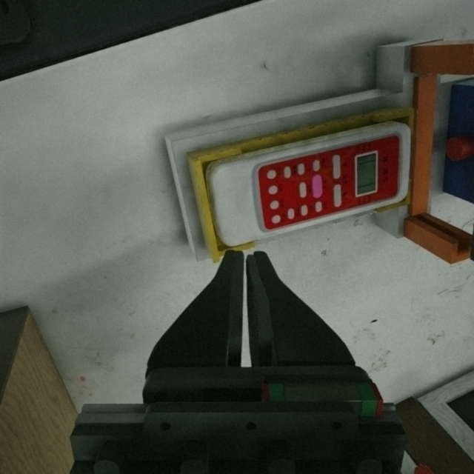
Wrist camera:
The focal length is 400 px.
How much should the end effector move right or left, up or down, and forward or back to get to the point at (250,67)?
Right by 0.2 in, up by 3.7 in and forward by 4.7 in.
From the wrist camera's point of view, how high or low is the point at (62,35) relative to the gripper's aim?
Up by 4.3 in.
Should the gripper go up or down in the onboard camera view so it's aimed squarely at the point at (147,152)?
Up.
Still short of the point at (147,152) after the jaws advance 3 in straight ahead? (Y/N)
Y.
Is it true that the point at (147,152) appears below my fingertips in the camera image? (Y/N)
N.
